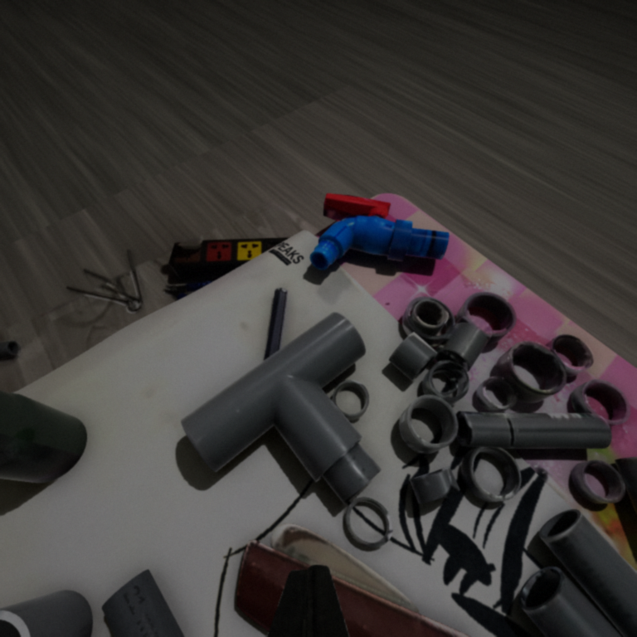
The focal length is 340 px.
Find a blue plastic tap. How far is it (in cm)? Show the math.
Pixel: (371, 231)
Opposite edges: (326, 230), (444, 253)
Apparent size = sqrt((444 - 326)**2 + (253 - 230)**2) = 120 px
True size ~ 9.1 cm
Distance from the camera = focal length * true size / apparent size = 340 * 9.1 / 120 = 25.8 cm
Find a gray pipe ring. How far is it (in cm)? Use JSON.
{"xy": [580, 481], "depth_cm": 19.0}
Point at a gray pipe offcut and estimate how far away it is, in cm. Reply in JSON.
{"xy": [571, 610], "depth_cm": 14.6}
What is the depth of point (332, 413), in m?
0.182
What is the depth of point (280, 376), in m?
0.187
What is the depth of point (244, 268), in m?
0.271
